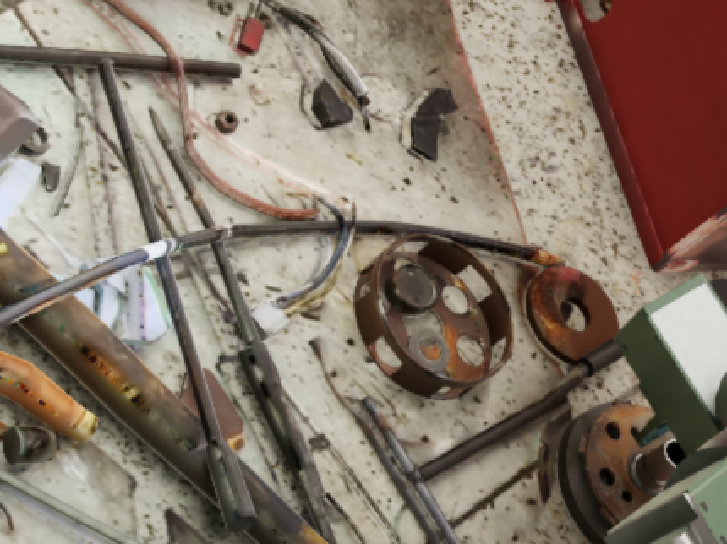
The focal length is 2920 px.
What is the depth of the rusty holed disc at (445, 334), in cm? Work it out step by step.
Real size ≈ 10.5 cm
Edge pixels: (383, 251), (482, 383)
Size in the image = sqrt((482 - 383)^2 + (383 - 251)^2) = 165 px
Depth = focal length * real size / size in the image = 2920 * 10.5 / 165 = 185.8 cm
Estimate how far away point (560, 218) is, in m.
1.89
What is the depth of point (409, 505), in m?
1.71
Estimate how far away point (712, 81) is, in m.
1.87
